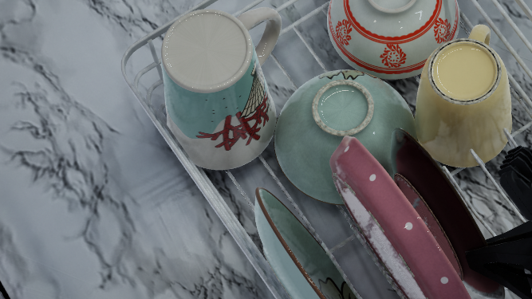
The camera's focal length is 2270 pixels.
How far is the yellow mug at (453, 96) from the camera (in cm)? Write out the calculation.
Real span ≈ 7.6 cm
Edge pixels: (417, 96), (510, 96)
Apparent span = 510 - 417 = 93 px
Depth = focal length * real span / apparent span = 2270 * 7.6 / 93 = 185.5 cm
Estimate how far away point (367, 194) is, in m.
1.726
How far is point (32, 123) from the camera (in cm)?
197.0
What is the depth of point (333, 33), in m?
1.943
